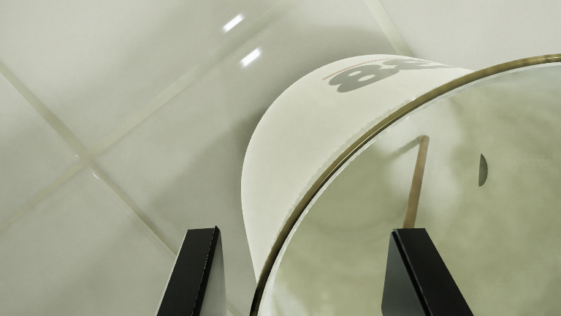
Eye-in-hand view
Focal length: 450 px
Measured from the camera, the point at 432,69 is 91 millimetres away.
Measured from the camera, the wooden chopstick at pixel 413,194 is 135 millimetres away.
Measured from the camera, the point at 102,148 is 154 millimetres away.
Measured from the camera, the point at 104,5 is 141 millimetres away.
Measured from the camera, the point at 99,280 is 166 millimetres away.
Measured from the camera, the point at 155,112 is 153 millimetres away.
